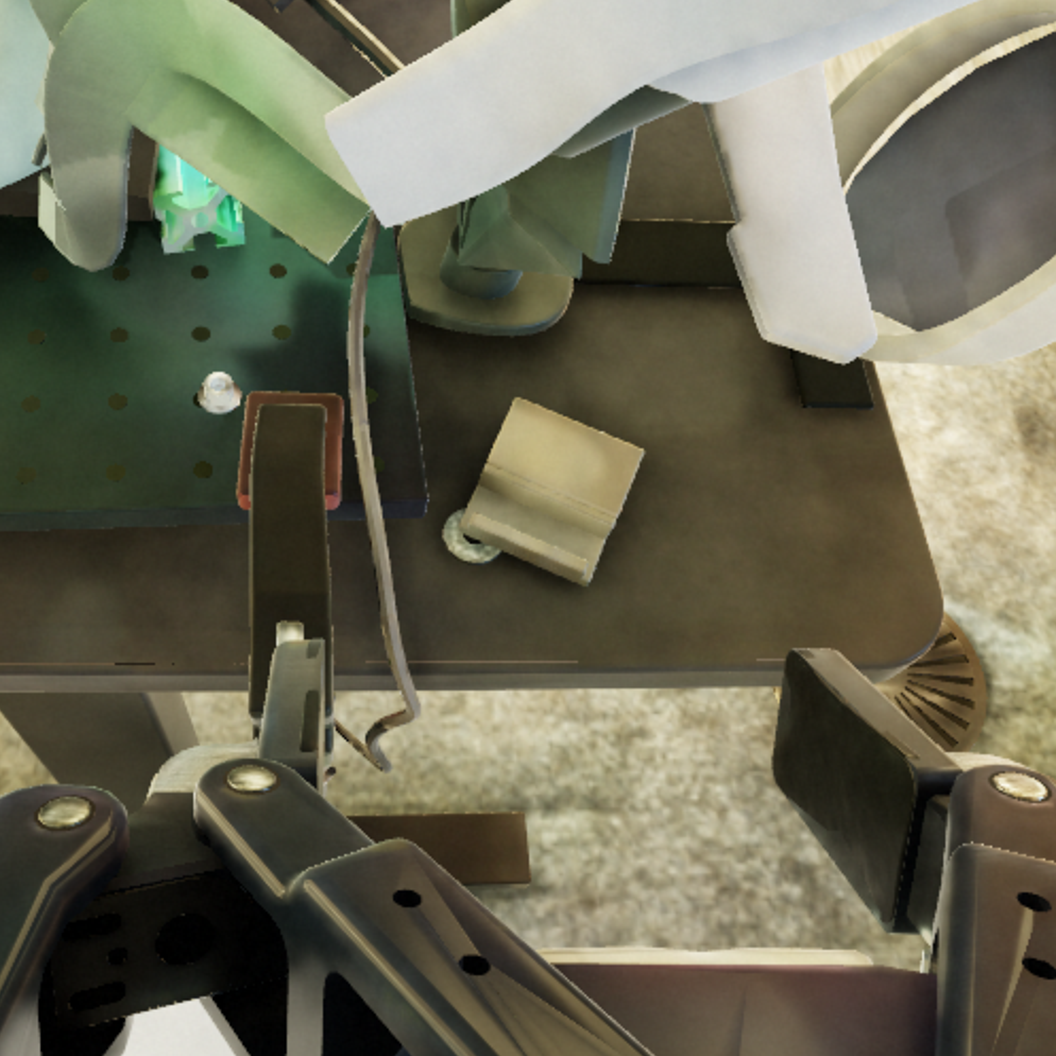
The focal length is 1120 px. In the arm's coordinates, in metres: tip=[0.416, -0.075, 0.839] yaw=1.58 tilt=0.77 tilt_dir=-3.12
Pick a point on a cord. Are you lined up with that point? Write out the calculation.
Cord: pixel (383, 763)
Going straight down, the gripper lands at: (369, 1040)
Error right in the image ≈ -0.014 m
Error up in the image ≈ 0.057 m
Image right, in the arm's axes = (cos(yaw), sin(yaw)) = (cos(1.58), sin(1.58)) = (-0.009, 1.000)
Image up, in the arm's axes = (-sin(yaw), cos(yaw)) = (-1.000, -0.009)
Move = error right × image right + error up × image up = -0.014 × (-0.009, 1.000) + 0.057 × (-1.000, -0.009) = (-0.057, -0.015) m
Target = tip + move = (0.416, -0.075) + (-0.057, -0.015) = (0.359, -0.090) m
Length of the move = √((-0.057)² + (-0.015)²) = 0.059 m
Lined up (within 0.02 m)? 0.059 ≥ 0.02, so no
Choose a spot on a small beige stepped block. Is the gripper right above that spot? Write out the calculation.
Small beige stepped block: pixel (540, 472)
Going straight down, the gripper lands at: (369, 1040)
Error right in the image ≈ 0.029 m
Error up in the image ≈ 0.113 m
Image right, in the arm's axes = (cos(yaw), sin(yaw)) = (cos(1.58), sin(1.58)) = (-0.009, 1.000)
Image up, in the arm's axes = (-sin(yaw), cos(yaw)) = (-1.000, -0.009)
Move = error right × image right + error up × image up = 0.029 × (-0.009, 1.000) + 0.113 × (-1.000, -0.009) = (-0.113, 0.028) m
Target = tip + move = (0.416, -0.075) + (-0.113, 0.028) = (0.303, -0.047) m
Length of the move = √((-0.113)² + 0.028²) = 0.116 m
Lined up (within 0.02 m)? 0.116 ≥ 0.02, so no
